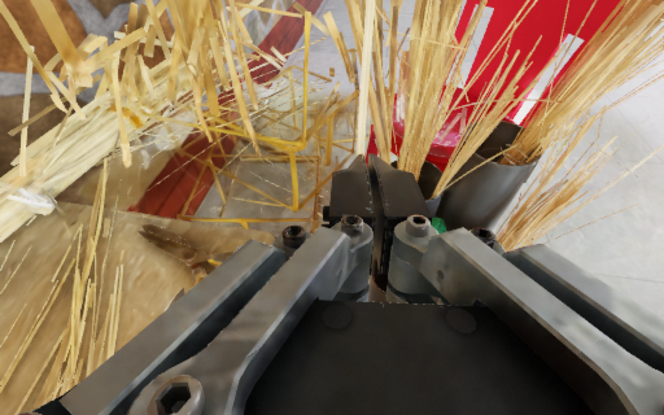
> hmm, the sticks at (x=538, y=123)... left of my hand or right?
right
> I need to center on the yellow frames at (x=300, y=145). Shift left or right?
left
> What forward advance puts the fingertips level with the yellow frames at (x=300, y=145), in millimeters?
328 millimetres
